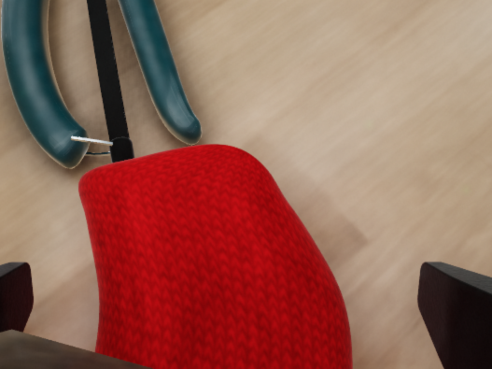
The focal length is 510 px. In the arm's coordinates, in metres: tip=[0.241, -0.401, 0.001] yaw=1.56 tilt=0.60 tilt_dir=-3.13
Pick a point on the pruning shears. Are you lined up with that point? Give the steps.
Pruning shears: at (41, 117)
Spot straight below the gripper: (227, 311)
Gap right in the picture ≈ -0.056 m
Gap up in the picture ≈ 0.056 m
Picture right, in the arm's axes = (cos(yaw), sin(yaw)) = (cos(1.56), sin(1.56)) = (0.011, 1.000)
Picture up, in the arm's axes = (-sin(yaw), cos(yaw)) = (-1.000, 0.011)
Move = gap right × picture right + gap up × picture up = -0.056 × (0.011, 1.000) + 0.056 × (-1.000, 0.011) = (-0.057, -0.055) m
New position = tip + move = (0.241, -0.401) + (-0.057, -0.055) = (0.184, -0.456) m
Distance to move = √((-0.057)² + (-0.055)²) = 0.079 m
Lined up (within 0.02 m)? 0.079 ≥ 0.02, so no
